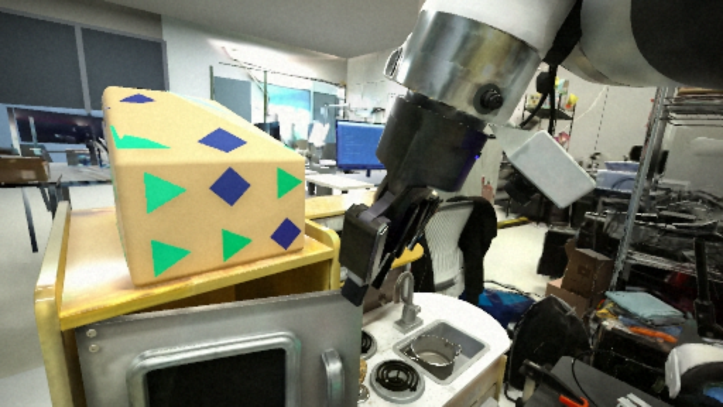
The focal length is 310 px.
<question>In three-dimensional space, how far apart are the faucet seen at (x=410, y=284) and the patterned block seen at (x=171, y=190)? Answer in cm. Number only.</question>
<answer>79.7</answer>
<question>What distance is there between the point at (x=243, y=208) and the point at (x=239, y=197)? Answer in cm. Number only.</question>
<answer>1.3</answer>
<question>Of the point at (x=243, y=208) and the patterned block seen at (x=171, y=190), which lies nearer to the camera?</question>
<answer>patterned block seen at (x=171, y=190)</answer>
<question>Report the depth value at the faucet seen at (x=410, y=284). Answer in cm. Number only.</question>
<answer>96.4</answer>
